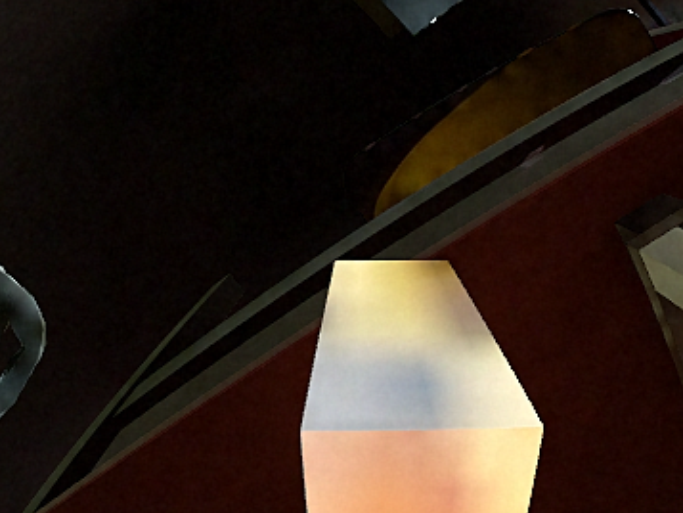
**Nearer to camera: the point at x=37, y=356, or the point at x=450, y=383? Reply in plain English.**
the point at x=37, y=356

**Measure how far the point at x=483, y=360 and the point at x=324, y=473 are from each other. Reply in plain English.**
About 1.7 inches.

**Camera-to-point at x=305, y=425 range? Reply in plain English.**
About 3.5 inches.

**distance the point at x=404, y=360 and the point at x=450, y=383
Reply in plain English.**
That's roughly 0.6 inches.

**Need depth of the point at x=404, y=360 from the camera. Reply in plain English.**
Its depth is about 4.5 inches.

